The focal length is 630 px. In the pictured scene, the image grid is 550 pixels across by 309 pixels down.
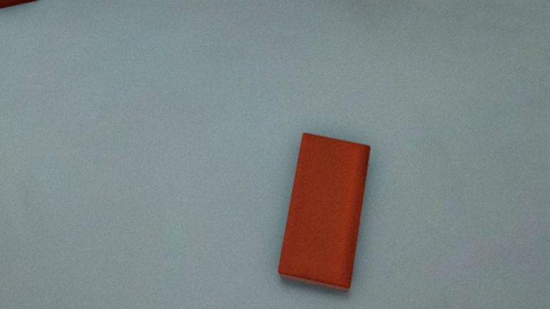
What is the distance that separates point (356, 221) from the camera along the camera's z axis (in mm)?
247

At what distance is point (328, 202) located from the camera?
0.819 ft

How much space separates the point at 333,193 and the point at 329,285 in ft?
0.12

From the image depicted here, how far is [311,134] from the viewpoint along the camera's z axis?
0.26 meters

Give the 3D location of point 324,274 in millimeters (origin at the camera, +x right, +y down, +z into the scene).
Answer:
(19, 46, 241)

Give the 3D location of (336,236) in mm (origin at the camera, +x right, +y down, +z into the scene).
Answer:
(24, 32, 245)

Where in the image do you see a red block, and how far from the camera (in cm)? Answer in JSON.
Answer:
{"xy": [323, 195], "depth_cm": 25.1}

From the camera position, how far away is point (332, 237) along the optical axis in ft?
0.81

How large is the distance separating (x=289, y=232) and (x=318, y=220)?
1.2cm

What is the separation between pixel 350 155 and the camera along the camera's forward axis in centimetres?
25.5

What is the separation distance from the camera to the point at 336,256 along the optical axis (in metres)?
0.24

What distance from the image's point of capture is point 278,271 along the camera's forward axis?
24.2 centimetres

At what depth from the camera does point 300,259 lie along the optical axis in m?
0.24
